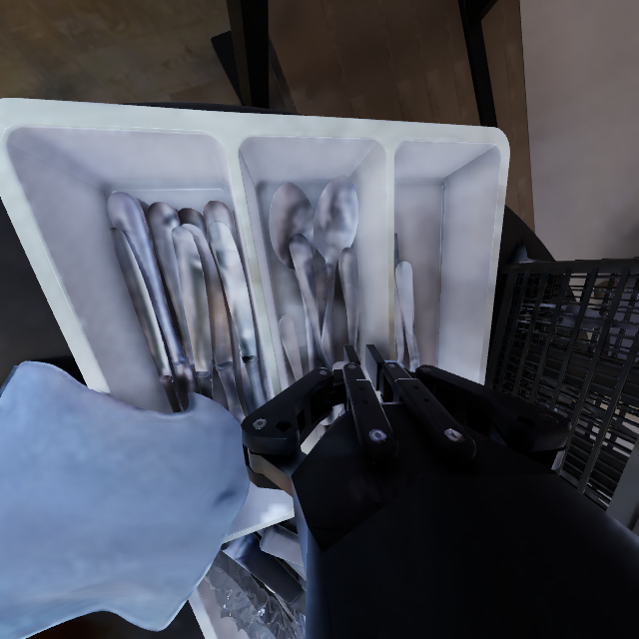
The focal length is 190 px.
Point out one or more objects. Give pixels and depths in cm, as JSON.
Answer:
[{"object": "knife", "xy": [167, 222], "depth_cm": 12.7}, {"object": "spoon", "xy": [338, 217], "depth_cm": 15.6}]

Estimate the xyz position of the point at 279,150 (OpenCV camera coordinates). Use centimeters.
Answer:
(-2.4, -9.9, 11.3)

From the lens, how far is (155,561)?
12.0cm

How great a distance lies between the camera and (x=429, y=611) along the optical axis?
2.4 centimetres

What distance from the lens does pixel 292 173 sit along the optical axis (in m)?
0.137

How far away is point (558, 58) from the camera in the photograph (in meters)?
0.957

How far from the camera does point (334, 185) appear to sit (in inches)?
5.55

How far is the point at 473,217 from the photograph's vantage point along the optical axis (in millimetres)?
160

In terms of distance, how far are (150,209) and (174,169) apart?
30mm

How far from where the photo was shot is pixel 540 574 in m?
0.024

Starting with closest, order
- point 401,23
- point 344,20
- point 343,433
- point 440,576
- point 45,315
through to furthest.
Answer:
1. point 440,576
2. point 343,433
3. point 45,315
4. point 344,20
5. point 401,23

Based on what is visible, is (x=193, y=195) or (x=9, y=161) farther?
(x=193, y=195)

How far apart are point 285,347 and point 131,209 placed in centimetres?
13.5

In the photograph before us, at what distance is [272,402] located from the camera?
90mm

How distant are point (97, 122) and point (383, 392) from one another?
19.8 centimetres

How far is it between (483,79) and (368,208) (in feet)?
4.726

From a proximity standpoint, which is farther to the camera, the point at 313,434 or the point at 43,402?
the point at 313,434

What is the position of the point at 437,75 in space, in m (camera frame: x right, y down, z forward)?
(0.517, -1.066, 0.841)
